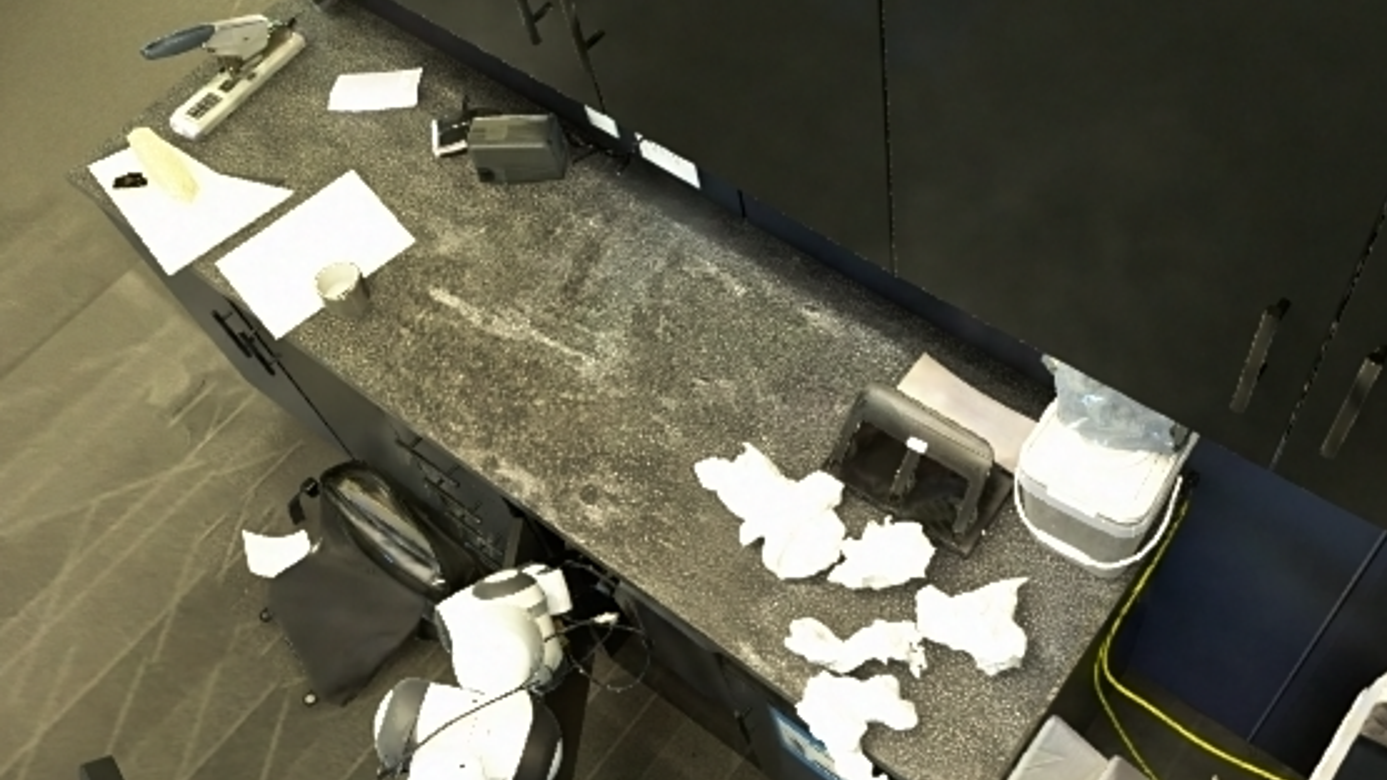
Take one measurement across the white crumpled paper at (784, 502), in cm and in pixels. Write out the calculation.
Actual size ≈ 23.4 cm
Edges: (744, 442), (827, 567)
Size in the image = √((827 - 744)² + (567 - 442)²) = 150 px
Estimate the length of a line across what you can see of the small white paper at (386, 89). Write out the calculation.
Actual size ≈ 17.1 cm
Edges: (330, 95), (419, 86)
Size in the image = √((419 - 330)² + (95 - 86)²) = 89 px
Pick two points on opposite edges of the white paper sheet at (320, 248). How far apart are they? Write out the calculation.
Actual size ≈ 29.2 cm
Edges: (245, 301), (382, 205)
Size in the image = √((382 - 245)² + (301 - 205)²) = 167 px
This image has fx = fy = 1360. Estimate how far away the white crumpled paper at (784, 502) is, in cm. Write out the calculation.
Depth = focal length × actual size / size in the image = 1360 × 23.4 / 150 = 212.2 cm
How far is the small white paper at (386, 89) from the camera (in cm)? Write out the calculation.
Depth = focal length × actual size / size in the image = 1360 × 17.1 / 89 = 261.3 cm
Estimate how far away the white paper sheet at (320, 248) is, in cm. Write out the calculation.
Depth = focal length × actual size / size in the image = 1360 × 29.2 / 167 = 237.8 cm
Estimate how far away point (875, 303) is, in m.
2.28
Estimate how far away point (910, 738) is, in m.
1.88
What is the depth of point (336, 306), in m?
2.33
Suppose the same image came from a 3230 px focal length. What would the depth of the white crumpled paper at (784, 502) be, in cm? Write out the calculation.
Depth = focal length × actual size / size in the image = 3230 × 23.4 / 150 = 503.9 cm
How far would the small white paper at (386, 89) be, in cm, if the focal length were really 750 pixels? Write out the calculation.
Depth = focal length × actual size / size in the image = 750 × 17.1 / 89 = 144.1 cm
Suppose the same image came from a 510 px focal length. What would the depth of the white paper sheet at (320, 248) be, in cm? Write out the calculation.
Depth = focal length × actual size / size in the image = 510 × 29.2 / 167 = 89.2 cm
